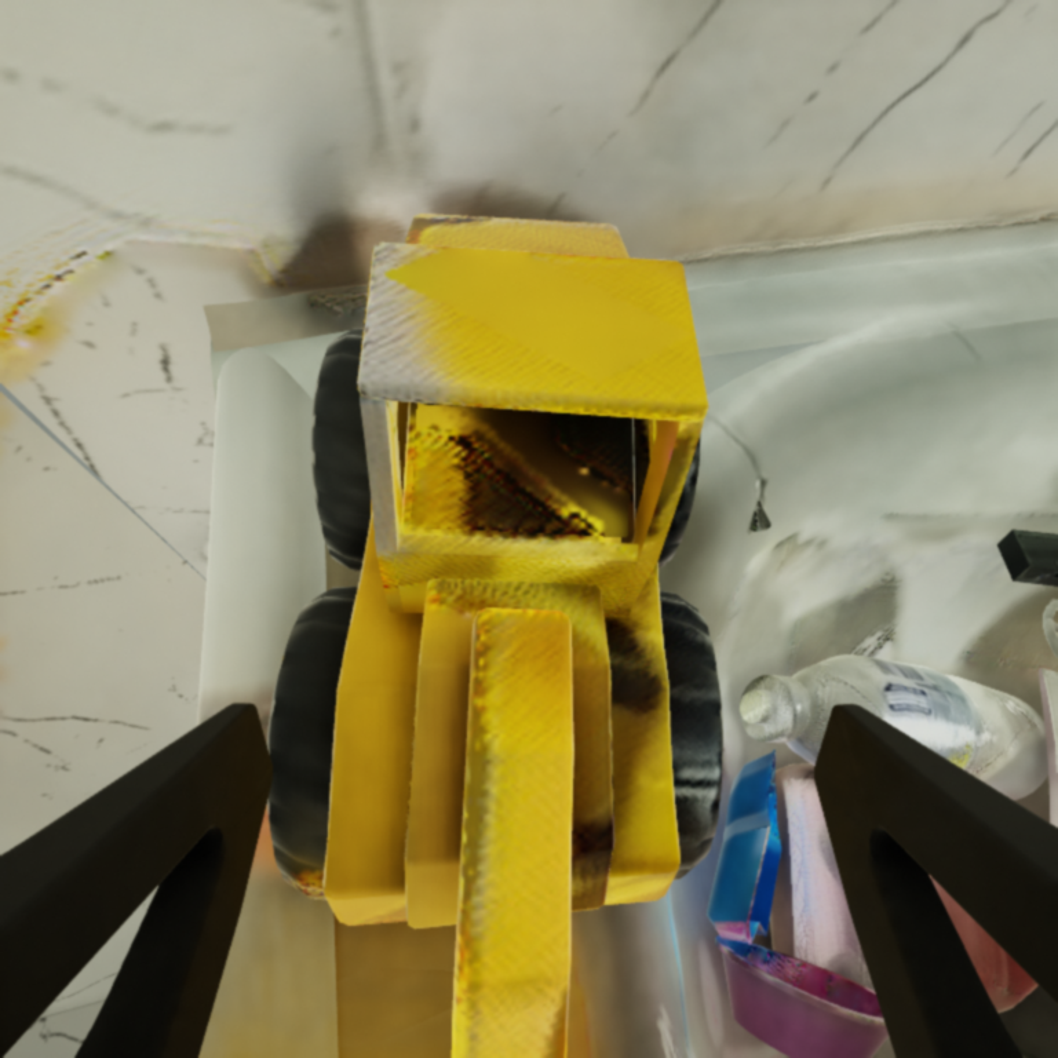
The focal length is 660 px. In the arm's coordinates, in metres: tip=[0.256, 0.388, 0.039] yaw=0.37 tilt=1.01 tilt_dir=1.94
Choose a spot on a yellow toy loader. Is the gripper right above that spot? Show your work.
Yellow toy loader: pixel (539, 398)
Where the gripper would land: (542, 745)
Gap right in the image ≈ -0.001 m
Gap up in the image ≈ 0.030 m
Image right, in the arm's axes = (cos(yaw), sin(yaw)) = (cos(0.37), sin(0.37)) = (0.932, 0.362)
Image up, in the arm's axes = (-sin(yaw), cos(yaw)) = (-0.362, 0.932)
Move = gap right * image right + gap up * image up = -0.001 * (0.932, 0.362) + 0.030 * (-0.362, 0.932) = (-0.012, 0.028) m
New position = tip + move = (0.256, 0.388) + (-0.012, 0.028) = (0.244, 0.416) m
Distance to move = sqrt((-0.012)^2 + 0.028^2) = 0.030 m
Lined up (within 0.02 m)? 0.030 >= 0.02, so no
